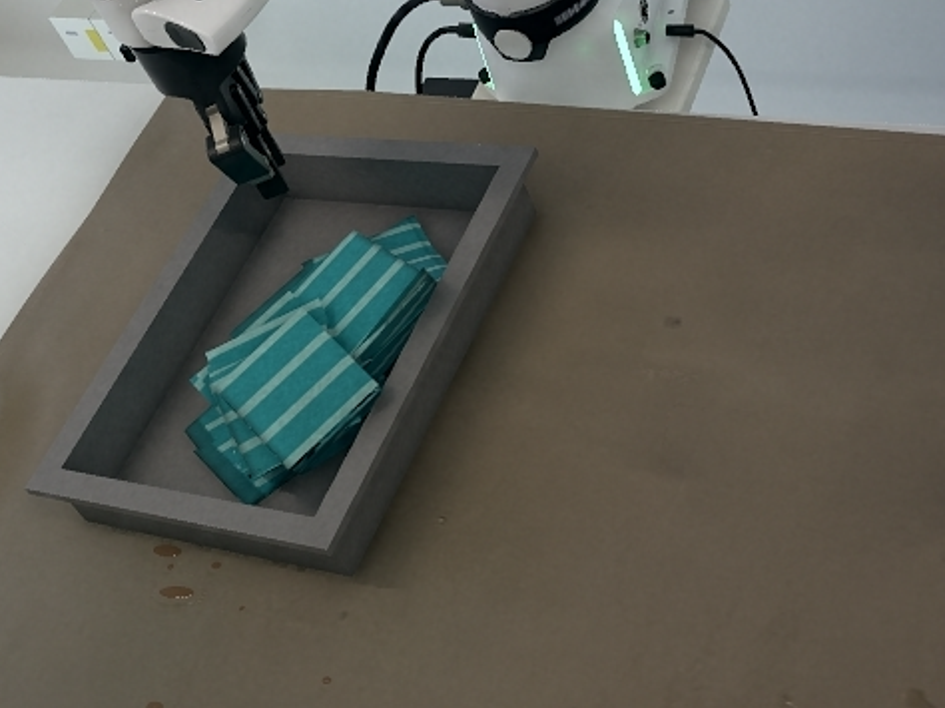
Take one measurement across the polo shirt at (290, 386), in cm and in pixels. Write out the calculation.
Physical span ≈ 24.3 cm
Endpoints: (207, 465), (436, 251)
Span in the image = √((436 - 207)² + (465 - 251)²) = 313 px
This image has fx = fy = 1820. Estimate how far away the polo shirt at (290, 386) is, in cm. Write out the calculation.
Distance from the camera = focal length · physical span / span in the image = 1820 · 24.3 / 313 = 141.3 cm
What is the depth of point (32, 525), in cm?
141.6
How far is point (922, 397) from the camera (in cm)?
117.8
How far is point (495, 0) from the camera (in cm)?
154.8
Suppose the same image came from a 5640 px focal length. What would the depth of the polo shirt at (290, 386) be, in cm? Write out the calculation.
Distance from the camera = focal length · physical span / span in the image = 5640 · 24.3 / 313 = 437.9 cm
